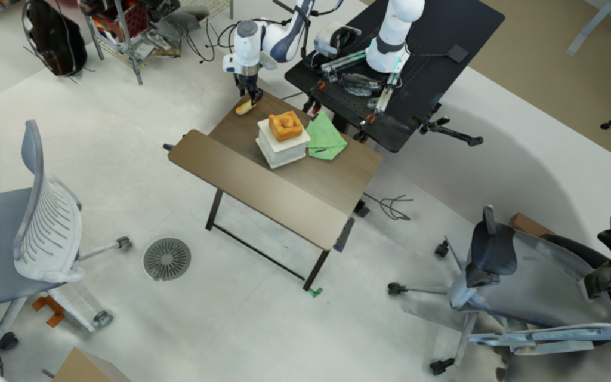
Input: I'd like the distance from the camera to the green towel at (321, 126).
Output: Close to 1.64 metres.
Input: Less than 2 metres from the camera: is that where the light chair at (37, 236) is?
Output: yep
Input: distance camera the white box at (274, 152)
Output: 1.43 metres from the camera.
Input: Say the depth of the point at (539, 342).
Output: Roughly 2.10 metres from the viewpoint.
